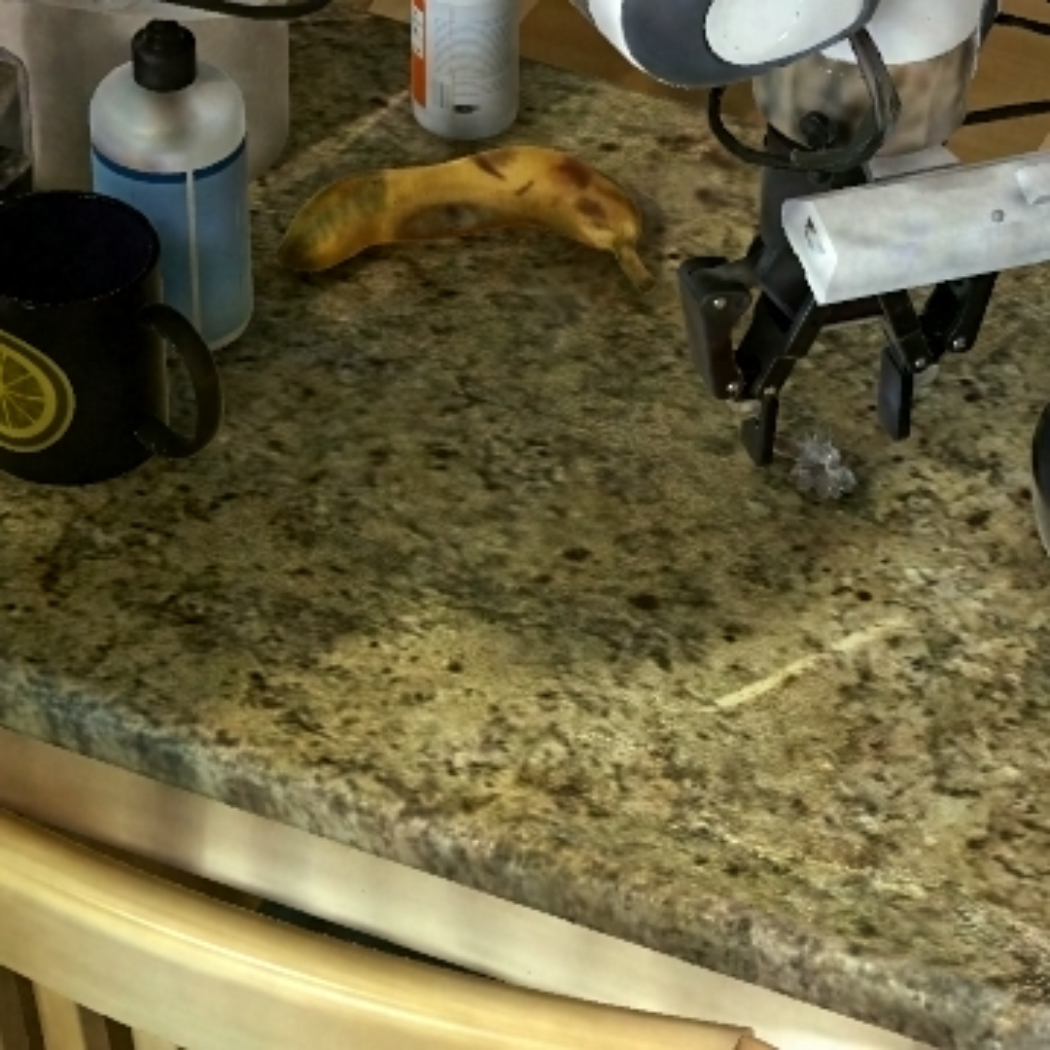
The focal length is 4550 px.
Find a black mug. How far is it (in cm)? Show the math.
Pixel: (115, 325)
Edge pixels: (112, 198), (112, 477)
Span in the image = 477 - 198 = 279 px
Actual span ≈ 11.9 cm
Distance = focal length · actual span / span in the image = 4550 · 11.9 / 279 = 194.1 cm
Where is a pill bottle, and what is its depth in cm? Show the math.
Pixel: (479, 48)
Edge pixels: (411, 70), (518, 70)
Span in the image = 518 - 411 = 107 px
Actual span ≈ 5.0 cm
Distance = focal length · actual span / span in the image = 4550 · 5.0 / 107 = 212.6 cm
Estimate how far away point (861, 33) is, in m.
1.75
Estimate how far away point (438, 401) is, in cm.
200.6
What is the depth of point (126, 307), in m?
1.90
